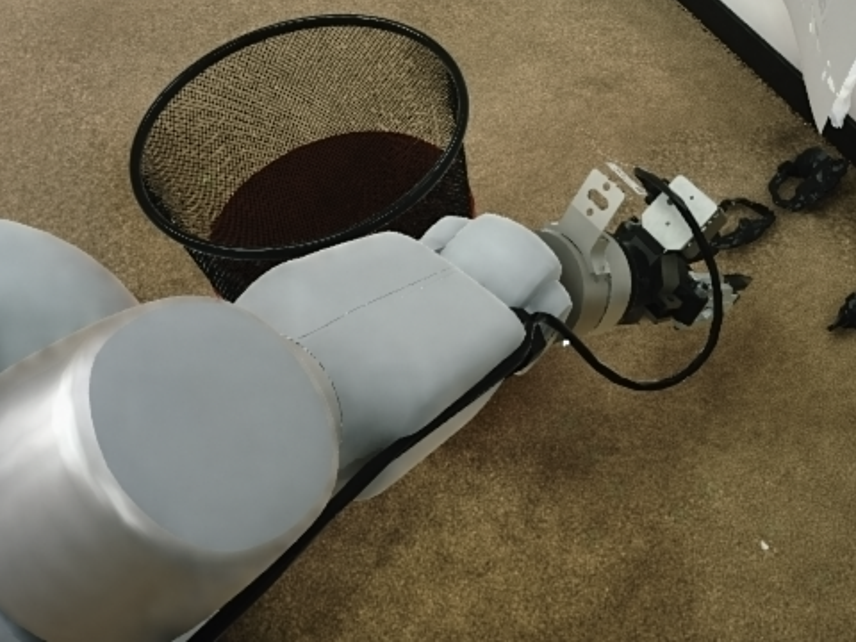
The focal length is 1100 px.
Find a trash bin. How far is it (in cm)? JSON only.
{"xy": [353, 175], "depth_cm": 94.2}
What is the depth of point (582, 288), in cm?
68.6
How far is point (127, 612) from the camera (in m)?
0.284
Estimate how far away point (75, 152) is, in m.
1.174
